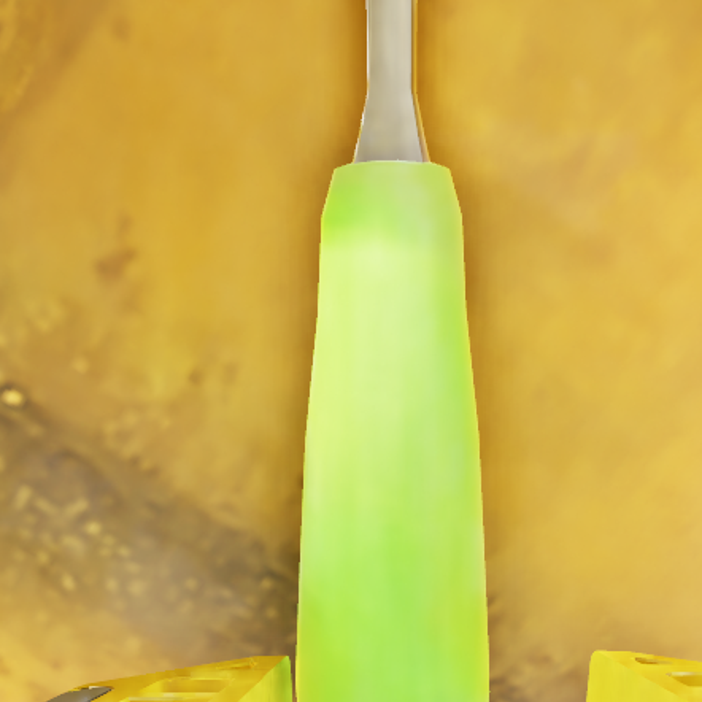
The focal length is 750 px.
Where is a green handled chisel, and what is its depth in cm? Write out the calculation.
Position in the image: (367, 698)
Opposite edges: (306, 422), (477, 422)
Apparent span = 477 − 306 = 171 px
Actual span ≈ 2.6 cm
Depth = focal length × actual span ÷ apparent span = 750 × 2.6 ÷ 171 = 11.4 cm
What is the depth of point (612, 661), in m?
0.123
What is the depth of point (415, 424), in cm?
10.7
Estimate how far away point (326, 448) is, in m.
0.110
